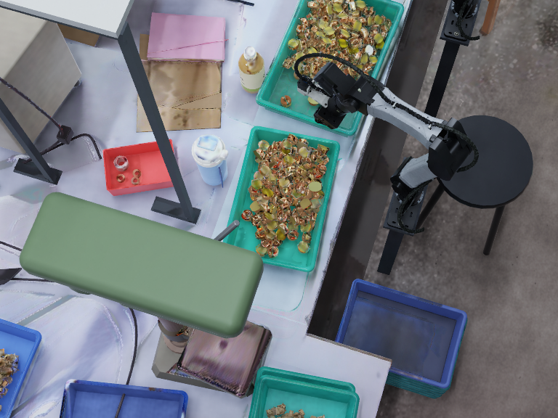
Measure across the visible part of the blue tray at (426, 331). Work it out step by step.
Actual size ≈ 36.2 cm
Edge pixels: (343, 316), (457, 351)
Apparent size = √((457 − 343)² + (351 − 316)²) = 119 px
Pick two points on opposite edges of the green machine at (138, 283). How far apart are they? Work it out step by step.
Actual size ≈ 42.6 cm
Edge pixels: (20, 254), (249, 312)
Apparent size = √((249 − 20)² + (312 − 254)²) = 236 px
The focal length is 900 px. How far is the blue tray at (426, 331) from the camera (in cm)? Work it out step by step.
Distance from the camera = focal length × actual size / apparent size = 900 × 36.2 / 119 = 273.8 cm
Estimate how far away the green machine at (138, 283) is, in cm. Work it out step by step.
Distance from the camera = focal length × actual size / apparent size = 900 × 42.6 / 236 = 162.5 cm
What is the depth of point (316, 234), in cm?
234.7
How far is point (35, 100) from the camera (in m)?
2.37
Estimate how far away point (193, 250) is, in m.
1.61
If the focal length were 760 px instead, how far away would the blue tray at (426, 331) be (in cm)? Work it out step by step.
Distance from the camera = focal length × actual size / apparent size = 760 × 36.2 / 119 = 231.2 cm
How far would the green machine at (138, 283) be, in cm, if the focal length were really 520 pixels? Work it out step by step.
Distance from the camera = focal length × actual size / apparent size = 520 × 42.6 / 236 = 93.9 cm
